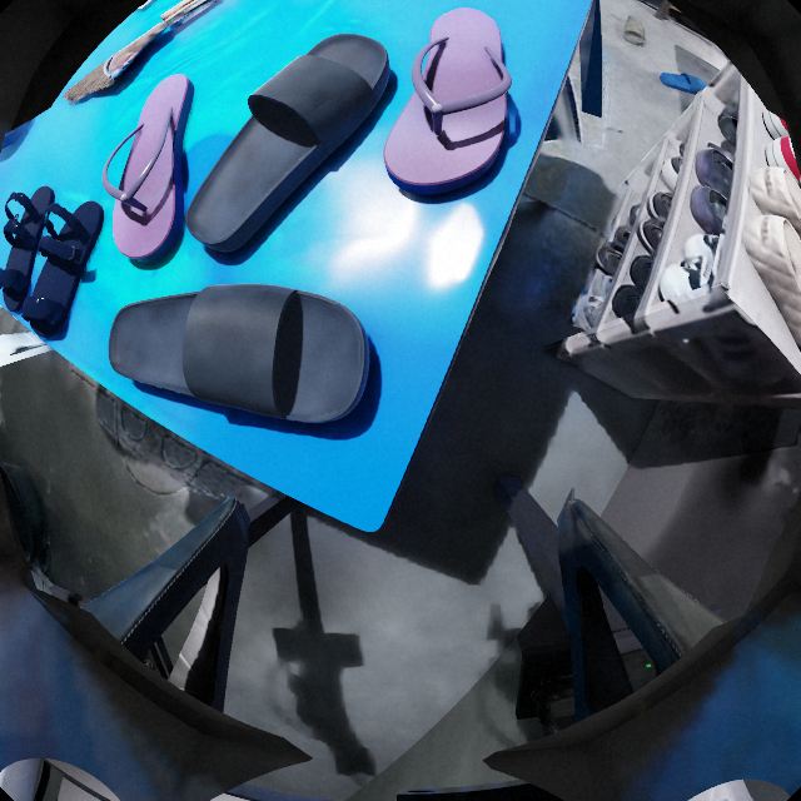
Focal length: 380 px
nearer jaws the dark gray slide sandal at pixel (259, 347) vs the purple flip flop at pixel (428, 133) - the dark gray slide sandal
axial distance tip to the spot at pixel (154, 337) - 197mm
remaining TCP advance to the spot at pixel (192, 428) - 165mm
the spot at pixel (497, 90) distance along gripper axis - 263mm
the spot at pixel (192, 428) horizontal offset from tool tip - left: 194mm
